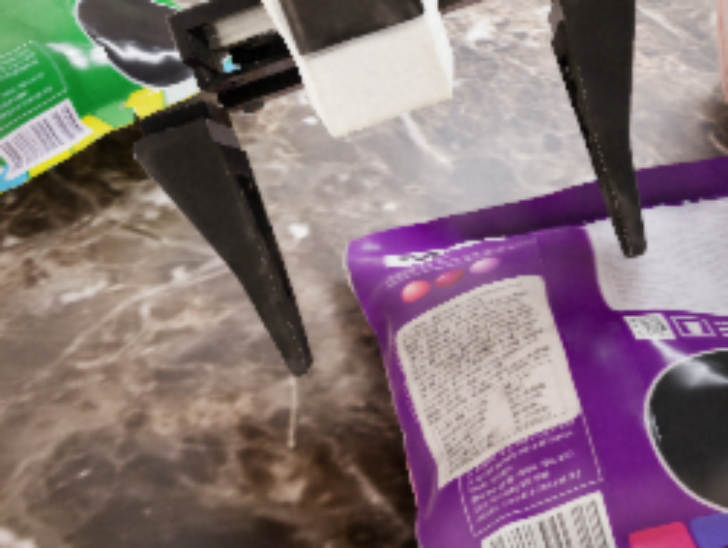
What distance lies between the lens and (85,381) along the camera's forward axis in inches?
20.97

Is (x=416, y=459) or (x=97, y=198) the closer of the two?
(x=416, y=459)

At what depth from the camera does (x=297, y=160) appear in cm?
59.9

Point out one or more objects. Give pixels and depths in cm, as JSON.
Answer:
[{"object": "purple snack bag", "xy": [709, 401], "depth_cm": 45.3}, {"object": "green snack bag", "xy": [15, 47], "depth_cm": 58.0}]

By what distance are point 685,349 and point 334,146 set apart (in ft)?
0.590

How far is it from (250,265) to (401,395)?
0.193 ft

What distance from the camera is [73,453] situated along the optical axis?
512 millimetres

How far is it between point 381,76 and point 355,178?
20.5 centimetres

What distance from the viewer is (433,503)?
0.464 m

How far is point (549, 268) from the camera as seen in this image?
497 mm

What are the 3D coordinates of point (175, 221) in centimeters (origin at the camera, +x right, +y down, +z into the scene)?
(-6.2, -1.7, 58.1)

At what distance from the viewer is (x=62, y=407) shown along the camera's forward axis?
526 millimetres

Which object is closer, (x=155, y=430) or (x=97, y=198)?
(x=155, y=430)

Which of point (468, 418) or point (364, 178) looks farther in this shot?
point (364, 178)

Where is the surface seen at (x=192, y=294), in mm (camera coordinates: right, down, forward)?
(-54, 6, 556)

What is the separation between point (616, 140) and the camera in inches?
18.29

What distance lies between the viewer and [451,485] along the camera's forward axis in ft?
1.515

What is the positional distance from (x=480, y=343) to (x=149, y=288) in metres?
0.127
